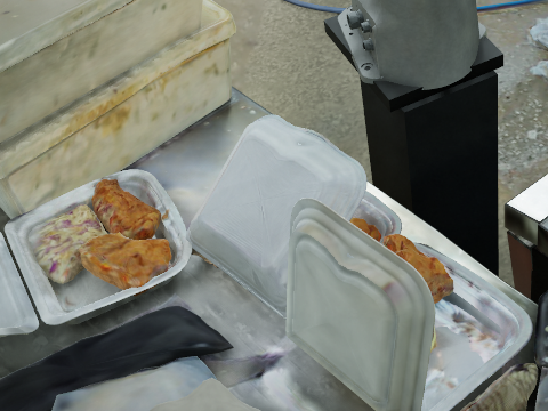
quick check: the white foam container @ column 385, row 361 or point column 170, row 35 closer to cam?
Answer: white foam container @ column 385, row 361
Find the depth of point column 298, row 316. (Unit: feet) Digits only.
Answer: 3.6
Identify whichever of point column 35, row 217 and point column 375, row 356 lies farther from the camera.
Answer: point column 35, row 217
Where along the depth axis is point column 257, row 241, counting from the camera? (Unit: feet) Digits only.
Answer: 3.9
Straight-line distance, the cream box @ column 148, row 25 to the coleslaw @ column 62, row 263? (Unit: feet) Digits only.
Answer: 1.0
